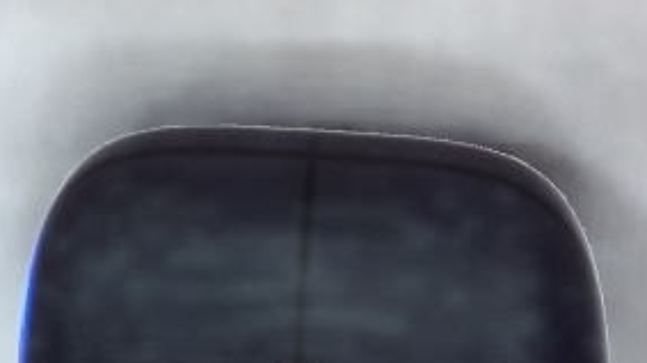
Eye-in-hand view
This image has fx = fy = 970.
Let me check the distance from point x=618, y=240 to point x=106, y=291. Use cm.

5.0 centimetres.

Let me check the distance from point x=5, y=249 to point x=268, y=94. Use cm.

3.7 centimetres.

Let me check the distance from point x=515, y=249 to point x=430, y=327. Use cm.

0.9 centimetres.

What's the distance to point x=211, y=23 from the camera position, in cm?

8.6 centimetres.

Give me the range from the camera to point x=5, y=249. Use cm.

10.7 centimetres.

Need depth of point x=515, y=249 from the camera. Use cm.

7.9 centimetres.

